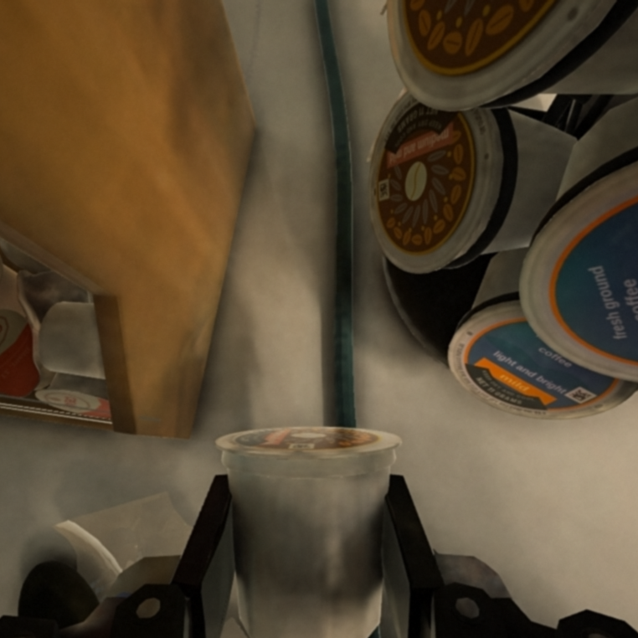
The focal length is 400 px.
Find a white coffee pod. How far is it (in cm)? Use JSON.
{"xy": [333, 531], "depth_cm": 8.8}
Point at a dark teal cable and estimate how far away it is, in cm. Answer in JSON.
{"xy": [344, 408], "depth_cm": 16.8}
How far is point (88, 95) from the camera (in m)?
0.098
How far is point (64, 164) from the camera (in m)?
0.093
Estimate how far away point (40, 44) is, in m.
0.083
